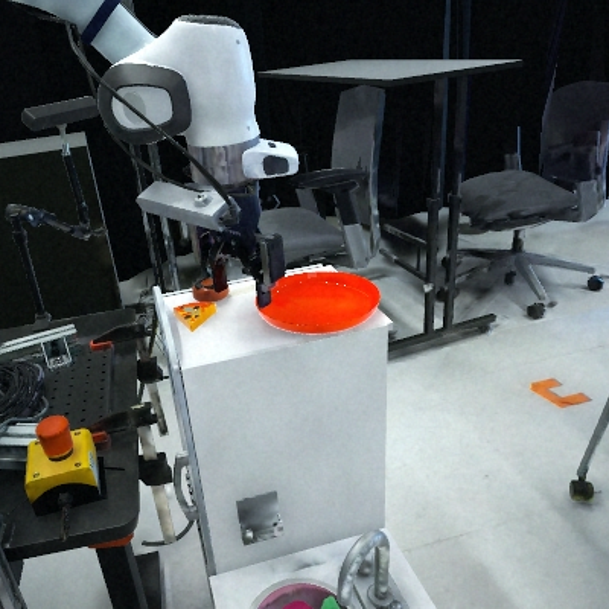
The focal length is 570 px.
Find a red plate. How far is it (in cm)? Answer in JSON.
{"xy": [347, 303], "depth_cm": 84.8}
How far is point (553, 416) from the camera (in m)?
1.820
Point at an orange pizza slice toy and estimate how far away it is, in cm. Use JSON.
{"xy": [188, 312], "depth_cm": 84.8}
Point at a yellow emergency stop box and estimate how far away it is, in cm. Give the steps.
Location: (63, 472)
Edges: (49, 417), (73, 506)
Size in the image = sqrt((73 - 49)^2 + (506 - 417)^2) = 92 px
Physical size ≈ 11.2 cm
Distance = focal length * physical size / size in the image = 570 * 11.2 / 92 = 69.4 cm
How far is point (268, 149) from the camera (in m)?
0.666
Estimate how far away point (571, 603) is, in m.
1.252
